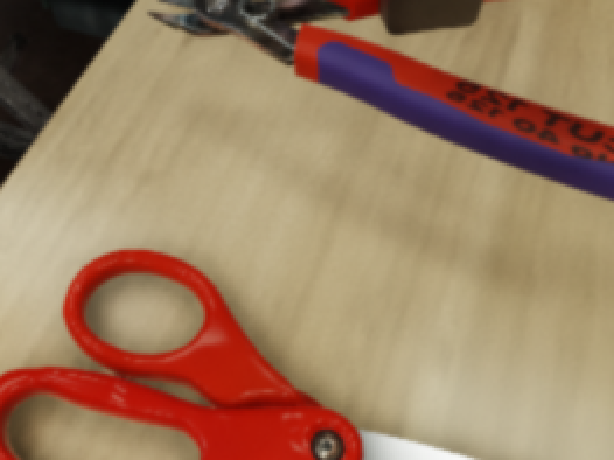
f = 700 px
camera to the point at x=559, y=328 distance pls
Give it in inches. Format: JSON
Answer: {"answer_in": 8.3}
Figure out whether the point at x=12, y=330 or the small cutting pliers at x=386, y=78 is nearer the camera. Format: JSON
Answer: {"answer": "small cutting pliers at x=386, y=78"}
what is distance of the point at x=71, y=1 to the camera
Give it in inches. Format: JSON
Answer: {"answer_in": 50.1}
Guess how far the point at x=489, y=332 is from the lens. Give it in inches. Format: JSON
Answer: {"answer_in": 8.3}
